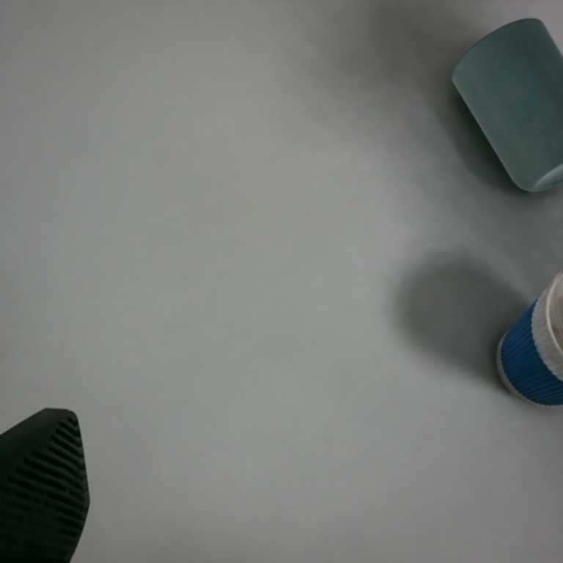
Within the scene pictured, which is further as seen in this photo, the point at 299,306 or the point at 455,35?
the point at 455,35

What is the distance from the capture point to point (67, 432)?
11.4cm

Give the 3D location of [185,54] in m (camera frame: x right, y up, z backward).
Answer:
(-0.072, 0.170, -0.510)

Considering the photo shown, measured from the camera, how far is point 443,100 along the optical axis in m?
0.519

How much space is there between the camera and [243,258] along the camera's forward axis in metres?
0.454

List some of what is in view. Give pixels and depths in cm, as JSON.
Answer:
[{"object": "blue sleeved cup", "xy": [517, 355], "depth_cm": 40.7}]

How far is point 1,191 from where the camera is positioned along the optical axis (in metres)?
0.453

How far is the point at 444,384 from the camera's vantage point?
0.436 metres

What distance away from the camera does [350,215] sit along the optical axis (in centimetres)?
47.4

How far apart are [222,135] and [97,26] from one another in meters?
0.132

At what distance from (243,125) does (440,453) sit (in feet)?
0.863

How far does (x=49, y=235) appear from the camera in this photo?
445 mm

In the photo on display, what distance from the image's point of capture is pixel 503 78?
17.99 inches

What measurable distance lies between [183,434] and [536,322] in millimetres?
214

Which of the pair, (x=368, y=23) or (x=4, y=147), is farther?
(x=368, y=23)

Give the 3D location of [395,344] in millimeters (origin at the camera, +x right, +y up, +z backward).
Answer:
(74, -41, -443)

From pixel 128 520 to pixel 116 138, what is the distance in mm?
255
